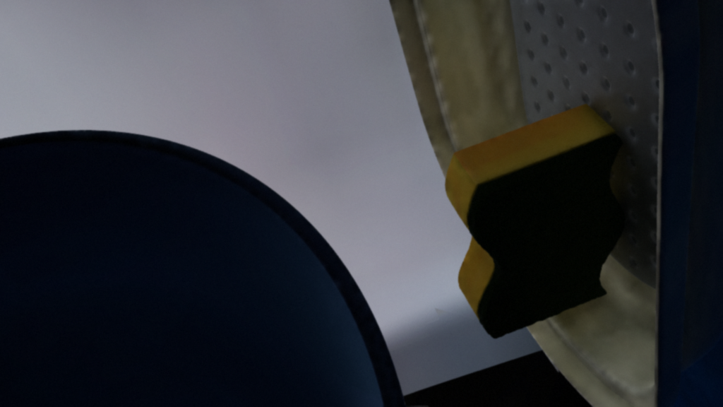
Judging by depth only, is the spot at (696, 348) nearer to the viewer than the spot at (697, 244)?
No.
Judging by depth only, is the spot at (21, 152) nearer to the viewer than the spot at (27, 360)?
Yes.
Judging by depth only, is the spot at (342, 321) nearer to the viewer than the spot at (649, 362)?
Yes.
